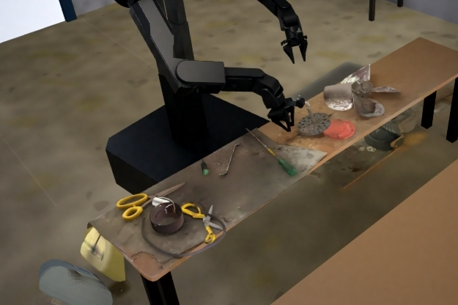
**Question:** the dark brown open cylinder at pixel (157, 218) how wide
Report lengths in meters. Round it.
**Answer:** 0.1 m

**Question:** How far apart are the grey perforated disc at pixel (319, 120) and the fan blade assembly at pixel (333, 94) in real space, point to point? Report lengths in meters. Round it.
**Answer:** 0.2 m

**Question:** What is the distance between the camera and the fan blade assembly at pixel (333, 94)? Report lengths in meters. Round it.
**Answer:** 2.3 m

**Question:** Depth reading at the yellow handled shears at pixel (138, 208)? Report lengths in meters. Round it.
**Answer:** 1.8 m

**Question:** Depth of the red disc at pixel (339, 130) from the viewer? Report lengths in meters. Round it.
**Answer:** 2.1 m

